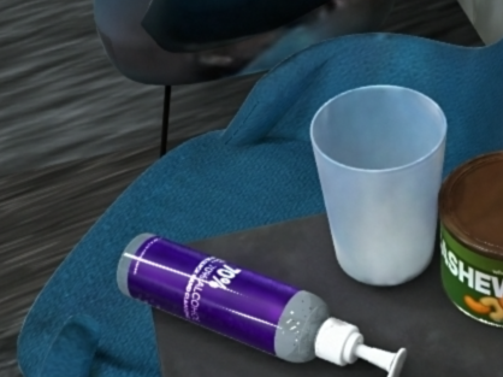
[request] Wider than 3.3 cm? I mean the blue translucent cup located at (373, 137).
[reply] yes
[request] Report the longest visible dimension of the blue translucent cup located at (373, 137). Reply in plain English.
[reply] About 14.0 cm.
